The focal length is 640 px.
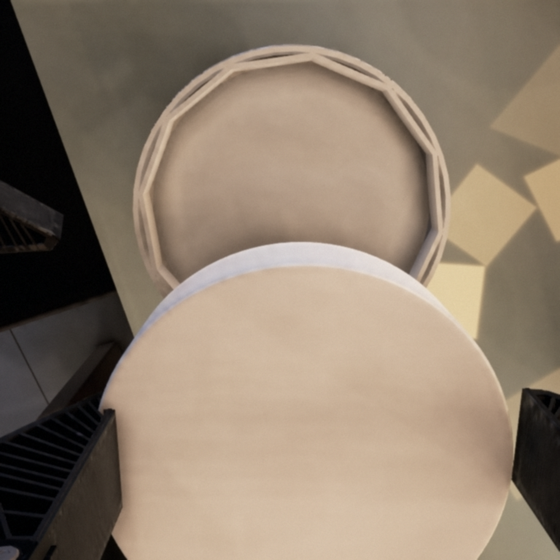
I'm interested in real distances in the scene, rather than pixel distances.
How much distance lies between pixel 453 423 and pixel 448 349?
0.72 inches

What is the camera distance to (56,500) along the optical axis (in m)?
0.113

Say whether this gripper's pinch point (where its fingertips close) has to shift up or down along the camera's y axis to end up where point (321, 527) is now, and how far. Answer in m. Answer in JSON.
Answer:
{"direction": "down", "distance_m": 0.026}

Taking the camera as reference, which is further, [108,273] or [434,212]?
[108,273]

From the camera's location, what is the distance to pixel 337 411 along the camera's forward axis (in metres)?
0.149

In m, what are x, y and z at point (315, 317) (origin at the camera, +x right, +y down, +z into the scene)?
(0.008, 0.008, 0.143)

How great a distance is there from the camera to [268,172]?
0.643 feet

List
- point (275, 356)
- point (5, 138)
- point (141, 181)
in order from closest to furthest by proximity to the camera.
point (275, 356) < point (141, 181) < point (5, 138)

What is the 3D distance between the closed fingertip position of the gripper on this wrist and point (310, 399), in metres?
0.039

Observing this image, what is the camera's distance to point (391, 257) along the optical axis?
0.203 metres

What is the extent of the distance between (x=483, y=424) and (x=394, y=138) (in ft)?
0.295

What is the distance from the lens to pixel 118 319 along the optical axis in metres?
1.076

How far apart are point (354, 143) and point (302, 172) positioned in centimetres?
1.8

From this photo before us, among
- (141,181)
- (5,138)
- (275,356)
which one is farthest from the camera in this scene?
(5,138)

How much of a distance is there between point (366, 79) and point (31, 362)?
1.038 meters

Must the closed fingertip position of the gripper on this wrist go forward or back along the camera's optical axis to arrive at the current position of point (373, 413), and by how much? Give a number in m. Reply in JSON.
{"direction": "back", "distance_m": 0.037}

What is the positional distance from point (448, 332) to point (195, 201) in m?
0.092

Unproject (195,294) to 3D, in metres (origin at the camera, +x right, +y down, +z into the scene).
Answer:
(-0.019, 0.003, 0.142)

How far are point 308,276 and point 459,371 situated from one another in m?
0.041

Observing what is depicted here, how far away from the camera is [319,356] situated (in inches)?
5.73

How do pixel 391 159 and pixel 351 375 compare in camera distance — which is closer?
pixel 351 375

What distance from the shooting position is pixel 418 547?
0.157 metres

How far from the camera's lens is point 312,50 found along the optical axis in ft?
0.587

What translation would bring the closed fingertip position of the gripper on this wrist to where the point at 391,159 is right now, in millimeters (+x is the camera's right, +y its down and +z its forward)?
(29, -72, 9)

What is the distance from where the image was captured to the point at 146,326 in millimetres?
145

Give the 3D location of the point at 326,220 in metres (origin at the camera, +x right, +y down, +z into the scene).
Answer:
(0.015, -0.019, 0.200)

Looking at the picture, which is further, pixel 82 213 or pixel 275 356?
pixel 82 213
